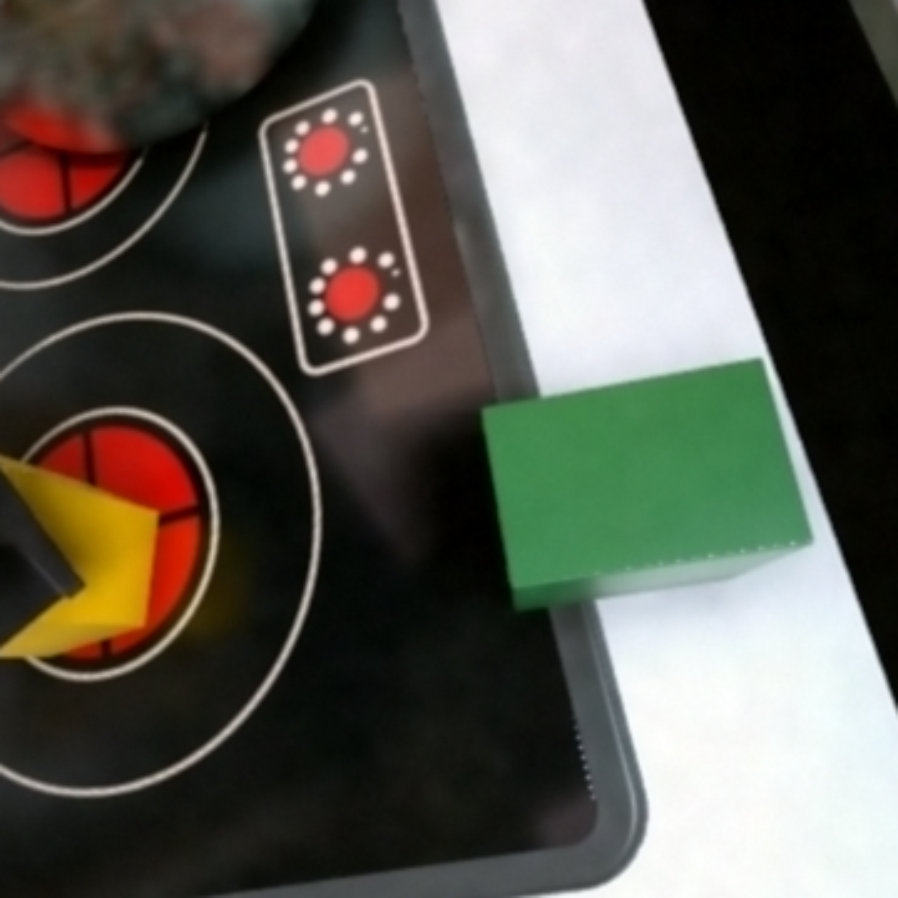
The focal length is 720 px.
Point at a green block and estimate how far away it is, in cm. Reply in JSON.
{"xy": [613, 466], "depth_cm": 9.5}
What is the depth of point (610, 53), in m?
0.152
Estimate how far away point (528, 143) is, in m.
0.153
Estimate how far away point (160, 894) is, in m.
0.139
